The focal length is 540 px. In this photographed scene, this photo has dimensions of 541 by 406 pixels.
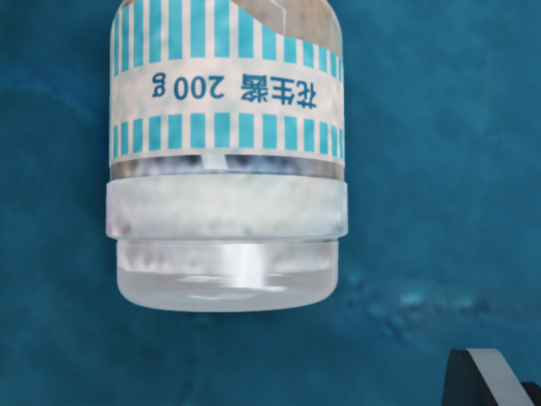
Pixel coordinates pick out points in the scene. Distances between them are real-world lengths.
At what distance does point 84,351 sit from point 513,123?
179mm

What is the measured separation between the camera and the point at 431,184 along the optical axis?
201 millimetres

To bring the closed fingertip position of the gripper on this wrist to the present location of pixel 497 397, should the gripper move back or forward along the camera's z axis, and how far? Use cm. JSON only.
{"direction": "back", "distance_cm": 2.3}

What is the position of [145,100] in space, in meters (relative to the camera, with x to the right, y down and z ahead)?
(-0.031, -0.026, 0.136)

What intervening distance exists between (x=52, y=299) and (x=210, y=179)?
0.10 metres

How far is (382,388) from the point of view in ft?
0.65

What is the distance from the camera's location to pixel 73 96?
20.2 centimetres

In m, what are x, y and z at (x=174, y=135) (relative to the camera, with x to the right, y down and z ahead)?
(-0.023, -0.016, 0.132)

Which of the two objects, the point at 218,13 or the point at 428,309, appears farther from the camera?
the point at 428,309

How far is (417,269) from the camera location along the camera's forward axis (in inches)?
7.83

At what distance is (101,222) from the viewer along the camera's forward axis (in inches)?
7.85

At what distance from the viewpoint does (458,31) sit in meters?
0.20

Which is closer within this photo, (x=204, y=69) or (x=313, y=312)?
(x=204, y=69)

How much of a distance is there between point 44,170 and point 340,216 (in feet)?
0.38

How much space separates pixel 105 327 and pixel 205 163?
0.10 m

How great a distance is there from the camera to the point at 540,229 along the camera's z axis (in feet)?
0.66

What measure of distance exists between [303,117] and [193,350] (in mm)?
103

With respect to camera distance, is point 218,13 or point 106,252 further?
point 106,252

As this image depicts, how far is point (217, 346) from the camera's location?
197mm

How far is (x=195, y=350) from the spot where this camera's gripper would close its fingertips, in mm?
101

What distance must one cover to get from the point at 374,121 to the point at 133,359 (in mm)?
125

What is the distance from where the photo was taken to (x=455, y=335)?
0.20 m

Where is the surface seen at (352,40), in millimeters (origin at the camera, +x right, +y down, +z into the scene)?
(31, -61, 203)

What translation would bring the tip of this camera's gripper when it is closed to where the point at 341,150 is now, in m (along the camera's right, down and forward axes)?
(0.033, -0.046, 0.053)

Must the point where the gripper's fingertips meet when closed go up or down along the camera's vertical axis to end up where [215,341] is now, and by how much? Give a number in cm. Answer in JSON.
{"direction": "down", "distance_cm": 2.0}
